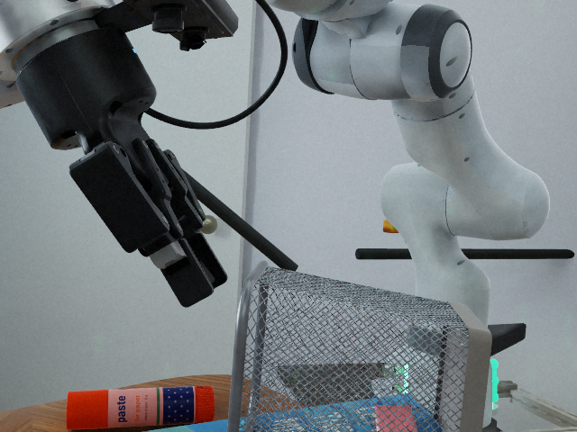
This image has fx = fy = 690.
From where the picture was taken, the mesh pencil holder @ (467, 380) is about 33.1 cm away.
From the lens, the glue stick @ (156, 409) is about 50.3 cm away.
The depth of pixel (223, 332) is 183.1 cm.
